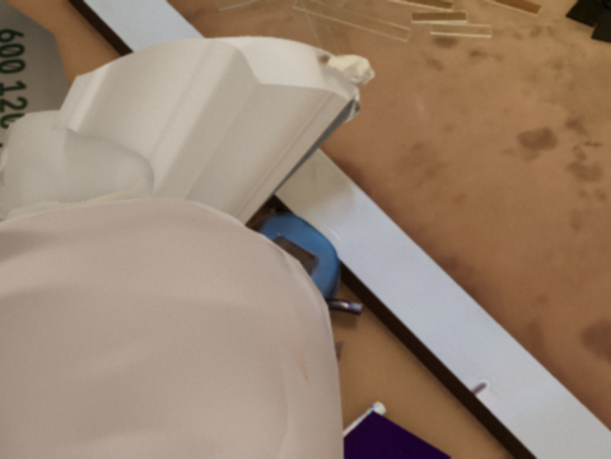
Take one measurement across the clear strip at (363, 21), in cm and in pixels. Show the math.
Physical size ≈ 7.4 cm
Edge pixels: (321, 9), (409, 35)
Size in the image = sqrt((409 - 321)^2 + (35 - 9)^2) = 92 px
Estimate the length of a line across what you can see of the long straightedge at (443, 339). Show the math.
Physical size ≈ 5.2 cm
Edge pixels: (421, 362), (477, 304)
Size in the image = sqrt((477 - 421)^2 + (362 - 304)^2) = 81 px
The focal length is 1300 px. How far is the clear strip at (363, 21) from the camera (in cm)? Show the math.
Depth = focal length * physical size / size in the image = 1300 * 7.4 / 92 = 104.6 cm
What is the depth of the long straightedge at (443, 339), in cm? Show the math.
Depth = focal length * physical size / size in the image = 1300 * 5.2 / 81 = 83.5 cm
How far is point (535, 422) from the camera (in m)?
0.786
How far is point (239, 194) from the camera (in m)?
0.825
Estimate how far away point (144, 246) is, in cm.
68.6
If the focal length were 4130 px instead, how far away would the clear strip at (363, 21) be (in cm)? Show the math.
Depth = focal length * physical size / size in the image = 4130 * 7.4 / 92 = 332.2 cm
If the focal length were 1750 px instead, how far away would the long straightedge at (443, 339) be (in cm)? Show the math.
Depth = focal length * physical size / size in the image = 1750 * 5.2 / 81 = 112.3 cm
